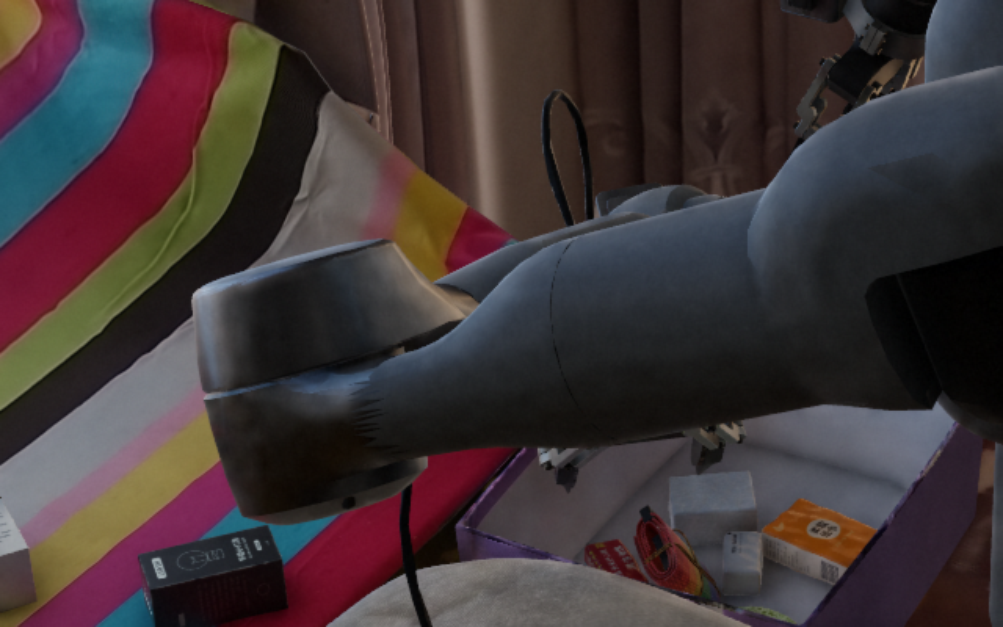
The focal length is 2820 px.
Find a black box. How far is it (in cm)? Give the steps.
Location: (251, 563)
Edges: (144, 597), (283, 565)
Span in pixels = √((283 − 144)² + (597 − 565)²) = 143 px
Physical span ≈ 8.7 cm
Distance from the camera = focal length × physical span / span in pixels = 2820 × 8.7 / 143 = 171.6 cm
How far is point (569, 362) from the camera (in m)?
1.13
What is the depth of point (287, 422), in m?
1.21
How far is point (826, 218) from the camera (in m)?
1.04
